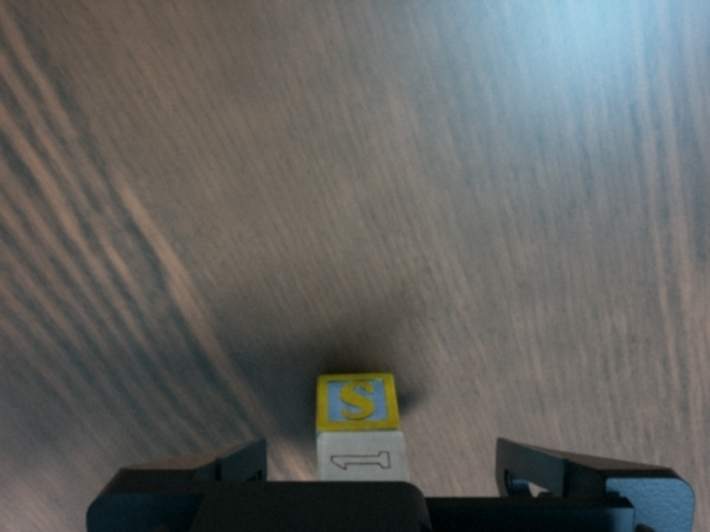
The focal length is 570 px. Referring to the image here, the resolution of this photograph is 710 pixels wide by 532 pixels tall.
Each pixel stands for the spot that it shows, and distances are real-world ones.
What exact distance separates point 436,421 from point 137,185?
15.4 centimetres

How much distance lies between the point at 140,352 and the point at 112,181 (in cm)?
7.1

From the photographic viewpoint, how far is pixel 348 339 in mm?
224

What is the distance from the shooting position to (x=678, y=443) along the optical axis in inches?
10.27

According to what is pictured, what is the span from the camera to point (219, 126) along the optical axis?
180mm

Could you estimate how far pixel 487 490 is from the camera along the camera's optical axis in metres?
0.27

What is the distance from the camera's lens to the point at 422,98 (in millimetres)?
178

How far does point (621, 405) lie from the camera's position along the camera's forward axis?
24.8 centimetres

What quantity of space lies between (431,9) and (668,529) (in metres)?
0.15

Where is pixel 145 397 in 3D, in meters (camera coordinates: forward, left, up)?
(0.234, 0.086, -0.054)

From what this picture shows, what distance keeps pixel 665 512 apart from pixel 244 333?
14.8cm

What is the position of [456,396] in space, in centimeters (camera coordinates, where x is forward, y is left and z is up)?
(24.1, -4.3, -5.5)

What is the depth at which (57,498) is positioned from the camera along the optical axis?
0.857 ft

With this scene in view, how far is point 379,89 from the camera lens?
176 mm

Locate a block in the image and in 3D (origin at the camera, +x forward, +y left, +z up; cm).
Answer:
(338, 415), at (21.3, 0.6, -5.5)

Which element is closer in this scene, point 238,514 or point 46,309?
point 238,514

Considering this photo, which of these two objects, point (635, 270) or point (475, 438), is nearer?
point (635, 270)
